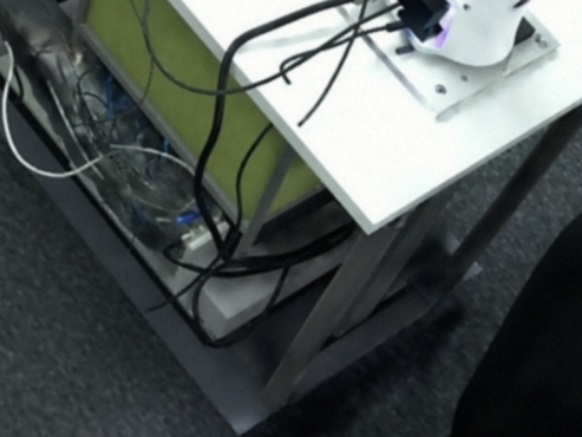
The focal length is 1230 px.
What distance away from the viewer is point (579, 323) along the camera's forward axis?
1347mm

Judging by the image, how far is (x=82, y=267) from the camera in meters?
2.178

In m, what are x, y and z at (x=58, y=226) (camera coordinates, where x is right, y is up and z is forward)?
(-0.410, -0.014, 2.210)

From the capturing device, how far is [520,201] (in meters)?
1.995

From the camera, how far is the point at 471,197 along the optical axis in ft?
8.200

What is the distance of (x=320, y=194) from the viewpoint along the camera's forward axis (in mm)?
1930

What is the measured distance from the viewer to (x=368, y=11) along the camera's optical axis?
1.604 meters

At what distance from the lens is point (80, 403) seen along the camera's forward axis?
2.043 metres

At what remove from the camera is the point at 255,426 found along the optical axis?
2101 millimetres

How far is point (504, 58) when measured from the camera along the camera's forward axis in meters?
1.629

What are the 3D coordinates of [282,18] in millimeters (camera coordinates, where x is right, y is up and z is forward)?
(-10, 248, 1536)
